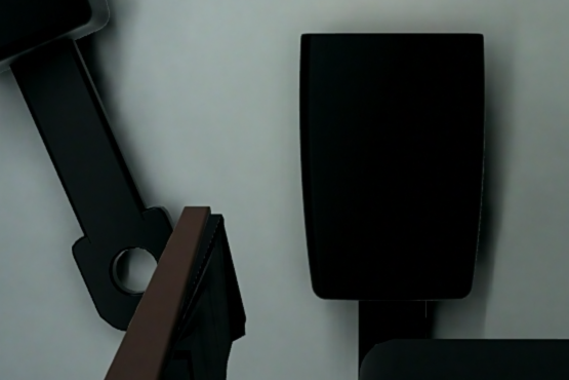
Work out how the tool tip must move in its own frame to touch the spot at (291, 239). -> Left by 3.8 centimeters / down by 6.4 centimeters / forward by 8.3 centimeters
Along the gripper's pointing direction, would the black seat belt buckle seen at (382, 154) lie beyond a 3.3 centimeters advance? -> Yes
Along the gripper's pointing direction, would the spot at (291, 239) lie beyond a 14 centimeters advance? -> No
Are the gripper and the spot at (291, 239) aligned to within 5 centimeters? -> No
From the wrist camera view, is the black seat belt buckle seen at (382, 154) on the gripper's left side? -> Yes
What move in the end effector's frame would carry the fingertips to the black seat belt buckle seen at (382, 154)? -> Left by 1.1 centimeters / down by 2.4 centimeters / forward by 7.0 centimeters
